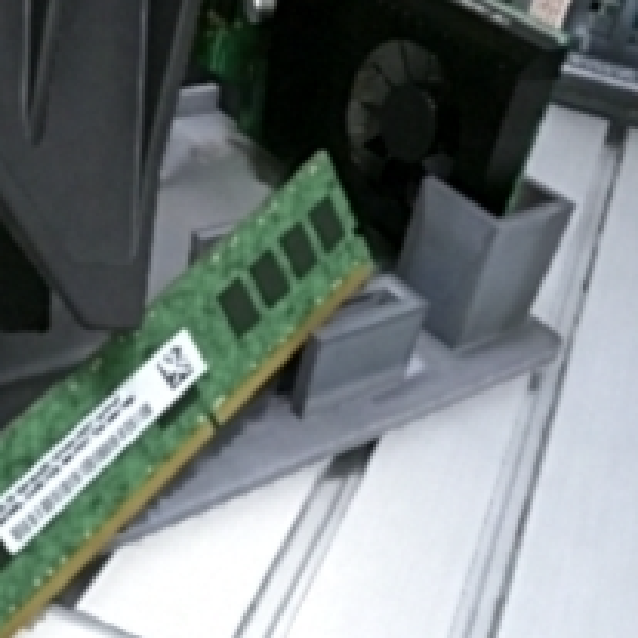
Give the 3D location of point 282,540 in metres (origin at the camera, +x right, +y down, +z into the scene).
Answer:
(-0.008, 0.048, 0.203)

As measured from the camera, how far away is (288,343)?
21.7 cm

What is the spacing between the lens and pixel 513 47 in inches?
9.53

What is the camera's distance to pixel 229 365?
0.204 meters

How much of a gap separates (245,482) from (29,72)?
0.097 m

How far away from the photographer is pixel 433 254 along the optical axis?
0.868 ft

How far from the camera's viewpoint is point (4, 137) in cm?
15.0

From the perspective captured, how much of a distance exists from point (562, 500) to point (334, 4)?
0.147m

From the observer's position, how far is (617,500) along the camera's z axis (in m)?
0.238

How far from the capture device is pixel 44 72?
151mm

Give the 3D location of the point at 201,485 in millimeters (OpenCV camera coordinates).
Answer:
(-26, 37, 204)

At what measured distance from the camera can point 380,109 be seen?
27.7cm
